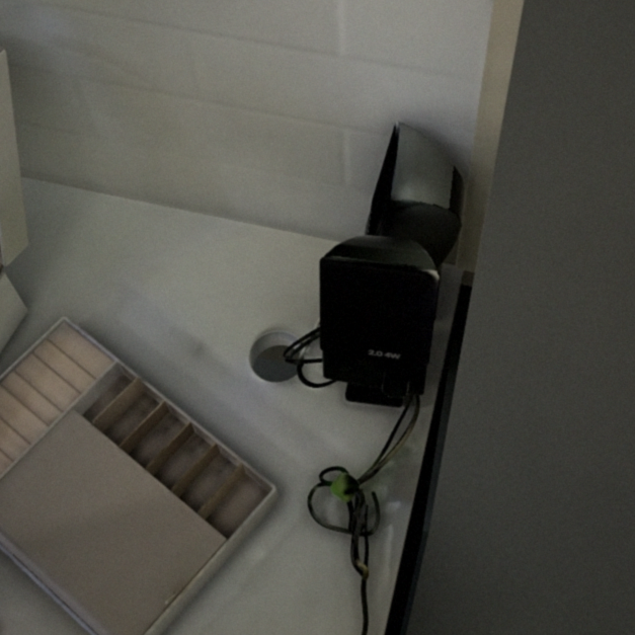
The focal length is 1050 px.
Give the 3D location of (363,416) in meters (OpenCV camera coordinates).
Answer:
(0.034, 0.074, 0.776)

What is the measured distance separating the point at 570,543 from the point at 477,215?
0.850 m

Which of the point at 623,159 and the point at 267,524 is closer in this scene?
the point at 267,524

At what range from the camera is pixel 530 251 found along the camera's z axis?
169.5 cm

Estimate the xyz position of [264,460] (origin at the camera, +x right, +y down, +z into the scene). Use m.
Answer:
(-0.038, 0.104, 0.764)

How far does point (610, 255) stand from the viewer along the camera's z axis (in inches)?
66.33

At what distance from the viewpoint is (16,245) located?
779mm

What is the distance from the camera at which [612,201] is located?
5.685 feet

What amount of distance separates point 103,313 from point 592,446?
93.2 centimetres

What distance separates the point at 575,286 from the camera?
166.2 cm

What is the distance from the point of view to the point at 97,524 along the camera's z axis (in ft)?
2.376

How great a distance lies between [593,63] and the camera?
6.132 ft

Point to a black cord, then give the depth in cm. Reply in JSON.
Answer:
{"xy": [342, 490], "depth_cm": 72.1}

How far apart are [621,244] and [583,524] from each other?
0.474 meters

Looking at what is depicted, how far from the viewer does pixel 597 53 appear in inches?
73.99

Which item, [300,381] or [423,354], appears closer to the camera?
[423,354]

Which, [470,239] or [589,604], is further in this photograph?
[589,604]

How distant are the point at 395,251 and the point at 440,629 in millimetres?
917
